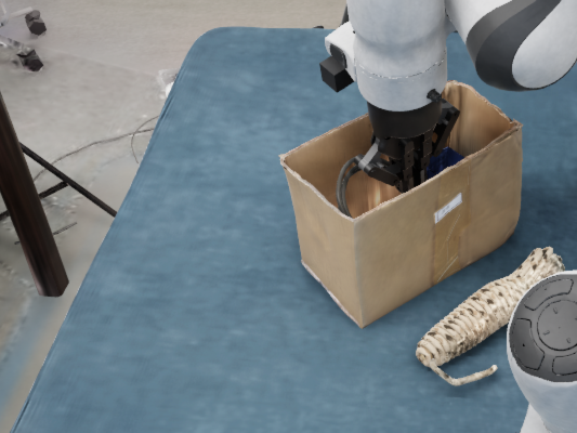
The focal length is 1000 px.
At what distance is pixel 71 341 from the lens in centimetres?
110.1

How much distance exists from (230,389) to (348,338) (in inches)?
5.43

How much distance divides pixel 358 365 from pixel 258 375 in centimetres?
10.5

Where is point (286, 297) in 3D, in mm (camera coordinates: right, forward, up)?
(-2, 1121, -91)

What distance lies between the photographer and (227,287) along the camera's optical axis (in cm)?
114.2

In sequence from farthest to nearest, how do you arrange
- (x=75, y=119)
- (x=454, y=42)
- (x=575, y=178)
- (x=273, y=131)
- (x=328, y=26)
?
(x=328, y=26)
(x=75, y=119)
(x=454, y=42)
(x=273, y=131)
(x=575, y=178)

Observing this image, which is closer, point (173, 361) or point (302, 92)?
point (173, 361)

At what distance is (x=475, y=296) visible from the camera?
1.040m

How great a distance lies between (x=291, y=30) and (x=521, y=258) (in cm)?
60.3

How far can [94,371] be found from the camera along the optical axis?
106.4cm

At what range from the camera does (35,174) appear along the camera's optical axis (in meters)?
2.601

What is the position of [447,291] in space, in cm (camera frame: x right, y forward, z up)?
(17.6, 110.3, -8.3)

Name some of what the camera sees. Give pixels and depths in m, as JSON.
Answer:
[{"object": "black cable", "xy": [342, 205], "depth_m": 1.056}]

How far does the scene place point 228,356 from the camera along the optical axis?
1.062 m

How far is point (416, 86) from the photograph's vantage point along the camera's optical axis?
93.5cm

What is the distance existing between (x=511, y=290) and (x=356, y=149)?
23.2cm

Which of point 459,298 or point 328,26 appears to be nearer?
point 459,298

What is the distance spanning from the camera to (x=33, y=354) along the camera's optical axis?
2118 millimetres
